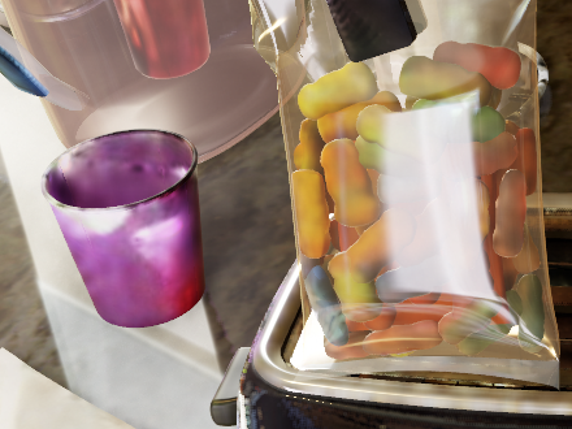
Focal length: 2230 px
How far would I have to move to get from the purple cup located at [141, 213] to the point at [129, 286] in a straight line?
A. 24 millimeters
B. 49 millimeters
B
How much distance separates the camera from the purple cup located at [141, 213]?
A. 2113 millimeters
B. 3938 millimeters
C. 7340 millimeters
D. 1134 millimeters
D
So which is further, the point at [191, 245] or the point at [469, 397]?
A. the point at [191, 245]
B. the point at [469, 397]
A
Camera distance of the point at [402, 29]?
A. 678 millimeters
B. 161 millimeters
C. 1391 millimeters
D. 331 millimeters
A
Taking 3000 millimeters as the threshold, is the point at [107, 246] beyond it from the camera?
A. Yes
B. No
B
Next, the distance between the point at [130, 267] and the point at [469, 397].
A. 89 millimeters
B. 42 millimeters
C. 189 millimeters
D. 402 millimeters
D
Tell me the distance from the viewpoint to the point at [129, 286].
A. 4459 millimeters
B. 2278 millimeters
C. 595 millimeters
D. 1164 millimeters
D
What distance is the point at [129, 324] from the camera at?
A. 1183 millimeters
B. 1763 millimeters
A
